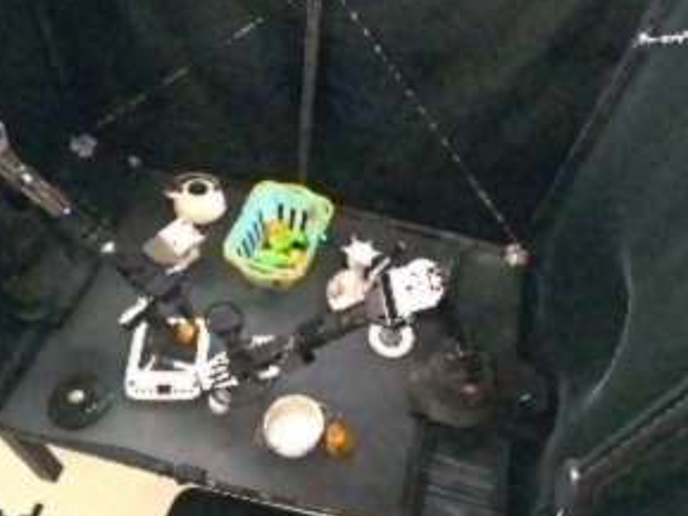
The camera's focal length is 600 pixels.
depth at the toy utensil stand at (x=365, y=253): 1.3 metres
the toy kettle at (x=205, y=208) camera depth: 1.5 metres
the toy knife block at (x=177, y=236) depth estimate: 1.4 metres
est. distance the surface at (x=139, y=10) to the toy basket at (x=263, y=277): 0.6 metres
